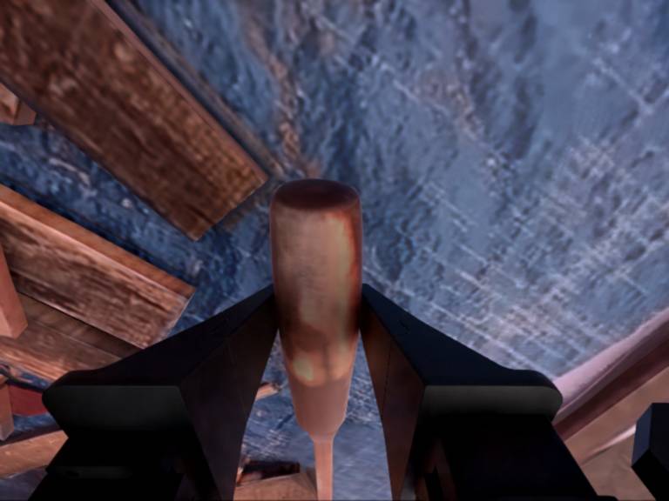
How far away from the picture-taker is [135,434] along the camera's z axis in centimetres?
6.5

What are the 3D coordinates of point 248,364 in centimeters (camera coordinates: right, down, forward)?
(-2.7, 3.6, 9.4)

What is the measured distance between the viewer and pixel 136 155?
0.406 feet

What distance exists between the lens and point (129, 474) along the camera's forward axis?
6.1 cm

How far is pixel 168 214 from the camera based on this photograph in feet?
0.446

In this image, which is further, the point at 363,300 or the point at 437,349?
the point at 363,300

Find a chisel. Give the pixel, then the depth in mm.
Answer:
[320,337], 107 mm

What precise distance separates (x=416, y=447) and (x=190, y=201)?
0.407 feet

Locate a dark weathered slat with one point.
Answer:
[196, 183]

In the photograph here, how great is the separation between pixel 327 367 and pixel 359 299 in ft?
0.099

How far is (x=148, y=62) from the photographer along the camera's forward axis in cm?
10.9

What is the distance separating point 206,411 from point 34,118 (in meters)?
0.160

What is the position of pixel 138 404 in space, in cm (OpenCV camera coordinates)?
(-4.0, 3.1, 6.1)

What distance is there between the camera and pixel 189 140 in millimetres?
121

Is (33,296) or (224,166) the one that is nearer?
(224,166)

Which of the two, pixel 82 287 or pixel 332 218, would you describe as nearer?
pixel 332 218

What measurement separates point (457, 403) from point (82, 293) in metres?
0.198

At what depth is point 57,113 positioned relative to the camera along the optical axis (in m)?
0.117

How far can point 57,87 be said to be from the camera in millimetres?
113
